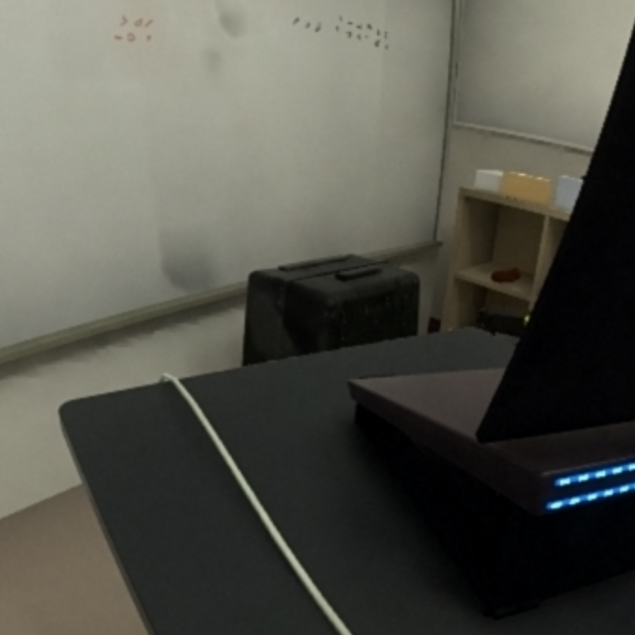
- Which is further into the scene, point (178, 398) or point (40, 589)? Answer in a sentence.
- Point (40, 589) is deeper.
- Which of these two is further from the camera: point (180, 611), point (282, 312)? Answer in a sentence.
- That would be point (282, 312).
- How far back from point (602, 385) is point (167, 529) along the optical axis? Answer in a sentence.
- Point (167, 529) is 0.078 metres farther back.
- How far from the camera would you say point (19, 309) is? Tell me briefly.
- 1.399 metres or so.
